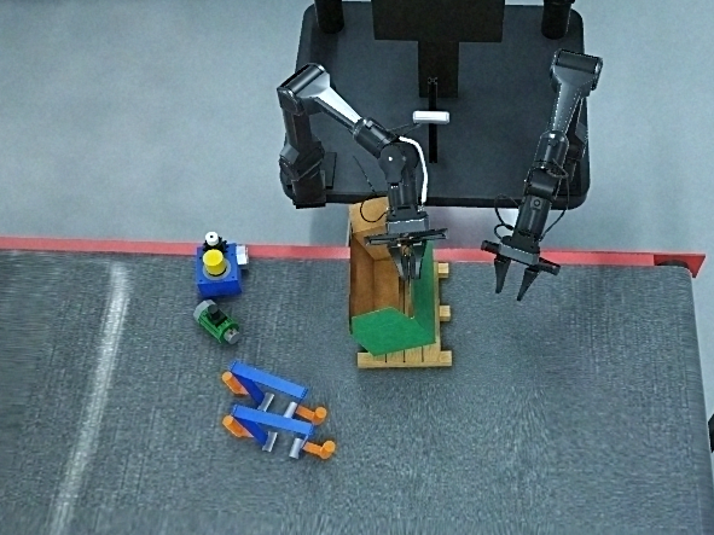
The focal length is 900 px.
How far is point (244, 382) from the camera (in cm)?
182.0
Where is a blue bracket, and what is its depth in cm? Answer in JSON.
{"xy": [236, 381], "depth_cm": 185.5}
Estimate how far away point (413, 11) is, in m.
2.024
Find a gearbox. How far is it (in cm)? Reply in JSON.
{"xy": [237, 254], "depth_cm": 199.6}
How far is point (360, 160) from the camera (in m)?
2.213
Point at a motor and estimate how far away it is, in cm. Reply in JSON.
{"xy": [214, 323], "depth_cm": 190.5}
